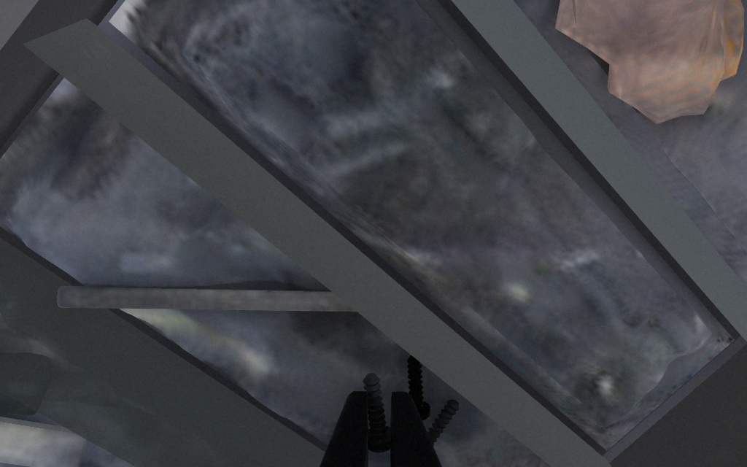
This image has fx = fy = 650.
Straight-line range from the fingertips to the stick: 5.3 cm.
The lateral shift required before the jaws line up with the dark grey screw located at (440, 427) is 1.4 cm to the right.
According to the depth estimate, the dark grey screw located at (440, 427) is 14.8 cm from the camera.
